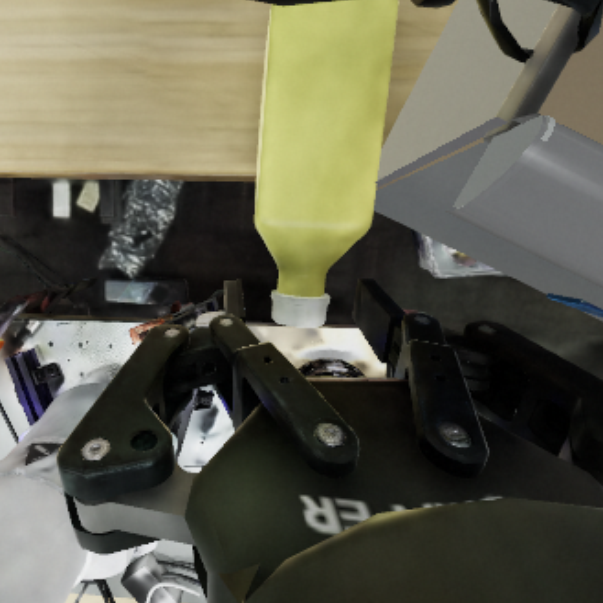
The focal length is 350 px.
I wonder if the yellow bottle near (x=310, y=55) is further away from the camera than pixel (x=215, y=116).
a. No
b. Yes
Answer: a
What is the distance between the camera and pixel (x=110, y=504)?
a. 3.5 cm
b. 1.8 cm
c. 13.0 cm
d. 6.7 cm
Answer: d
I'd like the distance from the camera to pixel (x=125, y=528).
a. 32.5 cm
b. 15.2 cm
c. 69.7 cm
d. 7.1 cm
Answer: d
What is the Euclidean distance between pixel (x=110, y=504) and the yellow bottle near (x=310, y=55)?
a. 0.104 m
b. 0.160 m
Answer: b
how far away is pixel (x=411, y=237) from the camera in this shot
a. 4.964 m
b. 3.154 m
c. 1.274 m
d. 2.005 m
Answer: c
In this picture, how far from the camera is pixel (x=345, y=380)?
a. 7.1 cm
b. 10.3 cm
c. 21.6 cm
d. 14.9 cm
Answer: b
